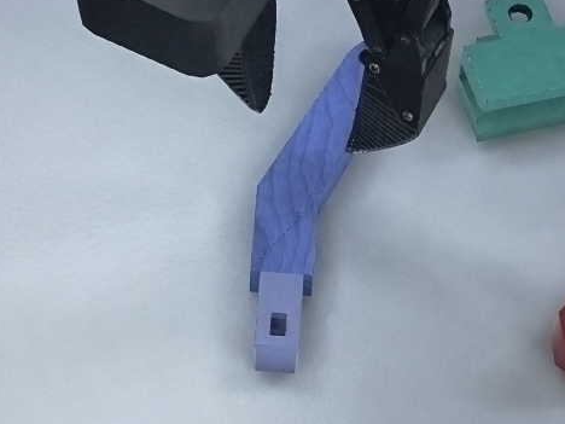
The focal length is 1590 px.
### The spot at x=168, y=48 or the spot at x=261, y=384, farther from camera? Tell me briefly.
My answer is the spot at x=261, y=384.

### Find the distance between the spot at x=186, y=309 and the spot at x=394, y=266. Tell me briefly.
About 3.6 inches.

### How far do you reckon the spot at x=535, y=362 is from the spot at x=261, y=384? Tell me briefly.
4.5 inches or so.

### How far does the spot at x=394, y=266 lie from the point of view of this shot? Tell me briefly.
Estimated at 26.7 inches.

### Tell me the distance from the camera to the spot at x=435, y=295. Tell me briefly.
26.4 inches from the camera.

